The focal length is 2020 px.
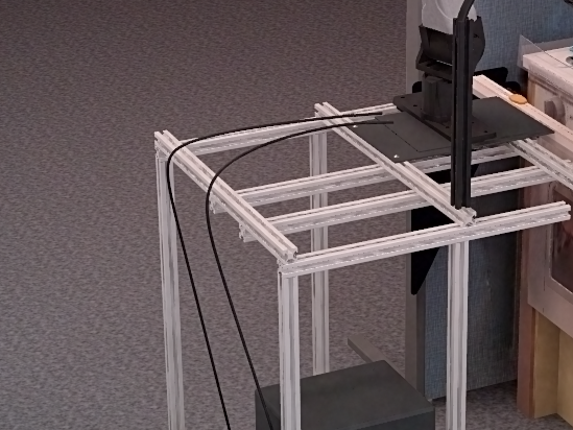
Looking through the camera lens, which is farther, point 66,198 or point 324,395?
point 66,198

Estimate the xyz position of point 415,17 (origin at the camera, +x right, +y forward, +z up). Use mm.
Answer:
(206, 3203, 314)

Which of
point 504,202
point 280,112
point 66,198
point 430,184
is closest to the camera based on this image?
point 430,184

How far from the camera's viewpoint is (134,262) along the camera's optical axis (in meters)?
4.039

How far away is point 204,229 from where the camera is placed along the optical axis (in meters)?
4.184

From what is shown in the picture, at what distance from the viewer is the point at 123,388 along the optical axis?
11.658 feet

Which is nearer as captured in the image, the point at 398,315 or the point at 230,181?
the point at 398,315

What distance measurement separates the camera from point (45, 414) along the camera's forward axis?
347.2cm

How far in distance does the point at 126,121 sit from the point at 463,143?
224.5cm

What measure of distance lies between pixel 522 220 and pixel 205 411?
974mm

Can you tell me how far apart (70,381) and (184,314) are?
0.322 m

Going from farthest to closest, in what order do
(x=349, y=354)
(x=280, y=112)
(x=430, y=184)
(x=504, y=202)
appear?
(x=280, y=112) → (x=349, y=354) → (x=504, y=202) → (x=430, y=184)

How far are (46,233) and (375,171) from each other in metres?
1.497

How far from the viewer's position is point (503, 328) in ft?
11.463

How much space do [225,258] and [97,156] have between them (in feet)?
2.114

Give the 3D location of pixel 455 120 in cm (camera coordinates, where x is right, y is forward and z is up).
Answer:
(21.8, 260.4, 12.2)

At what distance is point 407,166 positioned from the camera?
9.148 ft

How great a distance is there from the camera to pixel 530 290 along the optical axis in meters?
3.332

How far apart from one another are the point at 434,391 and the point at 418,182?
83.2 cm

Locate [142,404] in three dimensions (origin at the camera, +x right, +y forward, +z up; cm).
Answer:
(-25.0, 350.0, -32.9)

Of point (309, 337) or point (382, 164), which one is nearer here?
point (382, 164)

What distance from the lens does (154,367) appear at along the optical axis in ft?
11.888

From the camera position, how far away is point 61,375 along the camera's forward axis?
3604 mm
